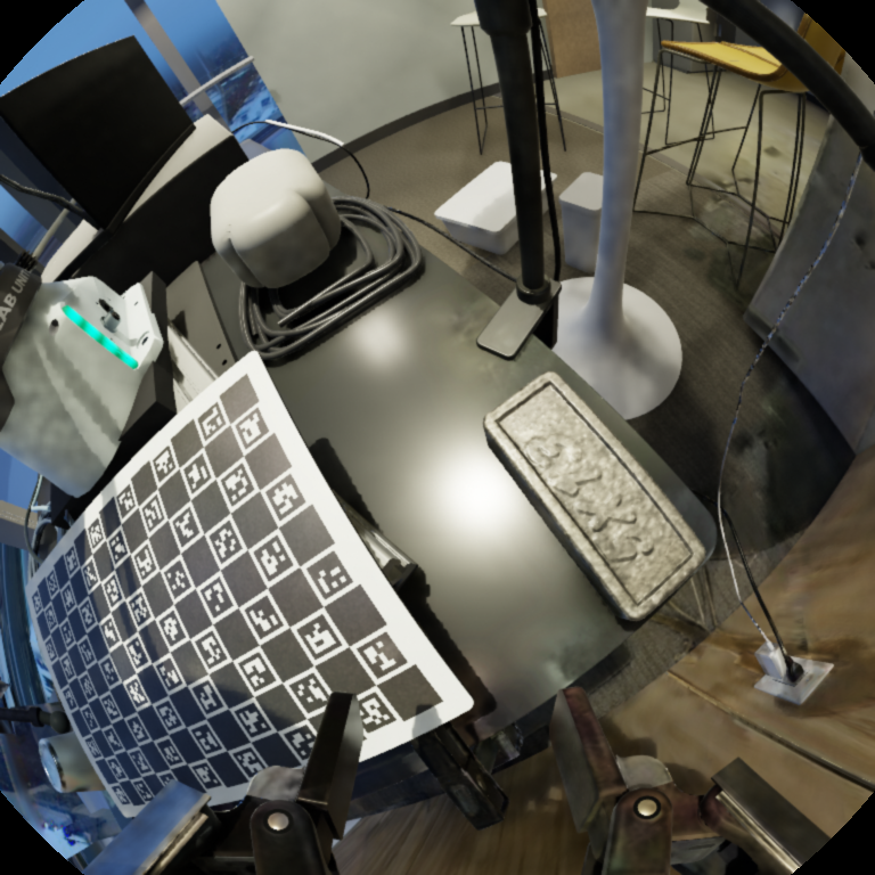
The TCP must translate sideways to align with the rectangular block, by 78 millimeters right.
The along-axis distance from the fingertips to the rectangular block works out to 80 millimeters.
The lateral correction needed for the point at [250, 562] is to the left.
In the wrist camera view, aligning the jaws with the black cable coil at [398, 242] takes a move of 37 millimeters left and 206 millimeters up.
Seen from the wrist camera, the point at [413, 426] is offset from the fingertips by 20 millimeters left.
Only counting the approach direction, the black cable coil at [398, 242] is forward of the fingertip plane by 226 millimeters.
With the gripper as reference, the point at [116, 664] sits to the left.
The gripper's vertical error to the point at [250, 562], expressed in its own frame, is 10 millimeters up.
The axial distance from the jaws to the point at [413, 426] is 156 millimeters.
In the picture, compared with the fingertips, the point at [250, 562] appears higher.
